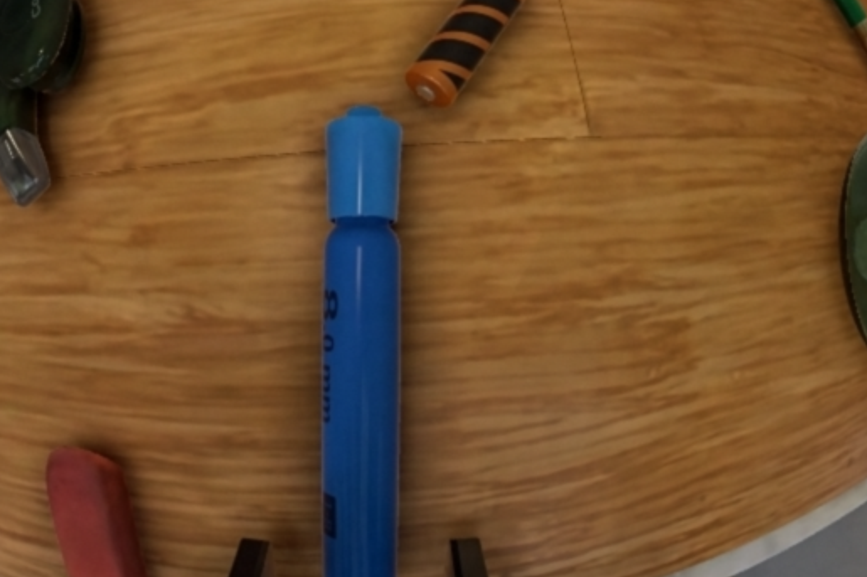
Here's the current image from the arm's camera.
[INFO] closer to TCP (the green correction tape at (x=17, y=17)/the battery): battery
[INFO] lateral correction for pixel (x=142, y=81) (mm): left 66
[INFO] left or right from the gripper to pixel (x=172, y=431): left
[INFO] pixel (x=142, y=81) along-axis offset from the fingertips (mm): 46
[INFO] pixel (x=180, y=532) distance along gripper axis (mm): 13
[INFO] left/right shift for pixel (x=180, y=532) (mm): left 50
